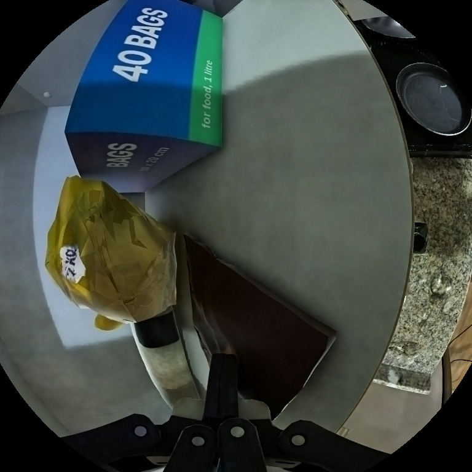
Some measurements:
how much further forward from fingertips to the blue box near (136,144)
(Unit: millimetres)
9 millimetres or so.

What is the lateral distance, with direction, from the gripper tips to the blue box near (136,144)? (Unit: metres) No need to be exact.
My estimate is 0.04 metres to the left.

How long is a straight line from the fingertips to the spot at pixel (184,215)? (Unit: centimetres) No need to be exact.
Around 11 centimetres to the spot at pixel (184,215).

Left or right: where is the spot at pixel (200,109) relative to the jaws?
Left!

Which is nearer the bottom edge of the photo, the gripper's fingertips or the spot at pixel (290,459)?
The spot at pixel (290,459) is nearer the bottom of the photo than the gripper's fingertips.

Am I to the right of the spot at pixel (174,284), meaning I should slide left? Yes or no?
yes

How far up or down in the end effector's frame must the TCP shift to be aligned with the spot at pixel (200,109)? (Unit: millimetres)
Move 132 millimetres up.

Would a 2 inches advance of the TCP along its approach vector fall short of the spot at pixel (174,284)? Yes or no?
yes

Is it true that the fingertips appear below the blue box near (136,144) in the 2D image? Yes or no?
Yes.

